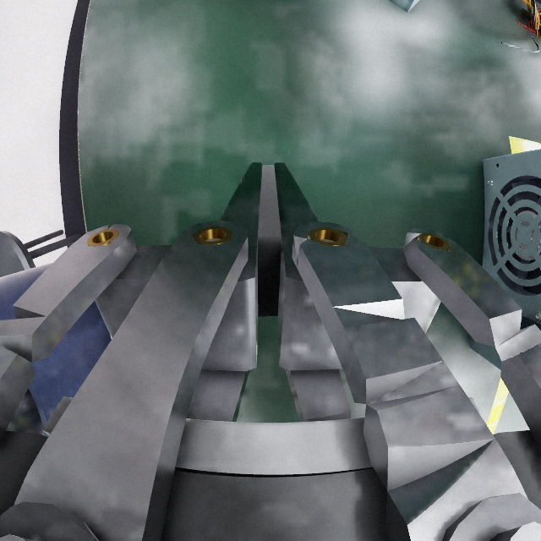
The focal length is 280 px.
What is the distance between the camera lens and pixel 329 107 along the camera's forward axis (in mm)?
151

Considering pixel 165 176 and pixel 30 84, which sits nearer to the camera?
pixel 165 176

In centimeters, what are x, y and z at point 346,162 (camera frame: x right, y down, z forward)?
(4.6, -6.6, 15.8)

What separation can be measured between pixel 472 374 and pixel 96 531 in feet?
0.898

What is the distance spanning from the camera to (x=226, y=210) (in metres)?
0.061

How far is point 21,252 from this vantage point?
45.6 cm

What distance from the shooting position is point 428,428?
17mm

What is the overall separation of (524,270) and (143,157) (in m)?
0.256

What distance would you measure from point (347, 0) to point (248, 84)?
0.366ft

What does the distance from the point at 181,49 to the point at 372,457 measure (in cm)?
21.6

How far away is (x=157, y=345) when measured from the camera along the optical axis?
0.023m

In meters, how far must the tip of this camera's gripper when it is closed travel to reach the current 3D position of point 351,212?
0.076

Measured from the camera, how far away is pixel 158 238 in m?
0.165

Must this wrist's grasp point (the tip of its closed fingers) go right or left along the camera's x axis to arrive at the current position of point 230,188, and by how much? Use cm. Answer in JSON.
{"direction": "left", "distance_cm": 2.3}

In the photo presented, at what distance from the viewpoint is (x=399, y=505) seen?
0.013 m

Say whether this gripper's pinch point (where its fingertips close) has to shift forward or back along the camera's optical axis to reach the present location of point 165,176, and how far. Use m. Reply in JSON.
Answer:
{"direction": "forward", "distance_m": 0.050}

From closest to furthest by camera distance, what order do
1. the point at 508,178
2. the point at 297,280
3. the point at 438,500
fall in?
the point at 438,500
the point at 297,280
the point at 508,178

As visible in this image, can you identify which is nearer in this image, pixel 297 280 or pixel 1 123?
pixel 297 280

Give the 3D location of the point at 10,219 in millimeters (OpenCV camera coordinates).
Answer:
(-1189, -234, 869)

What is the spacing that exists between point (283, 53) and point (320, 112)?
0.163ft

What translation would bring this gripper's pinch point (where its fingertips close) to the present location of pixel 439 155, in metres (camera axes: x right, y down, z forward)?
(0.117, -0.047, 0.050)

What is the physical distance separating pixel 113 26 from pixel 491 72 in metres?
0.311

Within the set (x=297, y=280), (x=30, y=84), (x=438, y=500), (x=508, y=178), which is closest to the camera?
(x=438, y=500)

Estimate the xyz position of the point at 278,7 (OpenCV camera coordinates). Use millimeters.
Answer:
(6, -186, 135)

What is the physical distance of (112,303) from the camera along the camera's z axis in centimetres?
4.2

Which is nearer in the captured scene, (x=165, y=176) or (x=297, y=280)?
(x=297, y=280)

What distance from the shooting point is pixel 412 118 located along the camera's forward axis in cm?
15.2
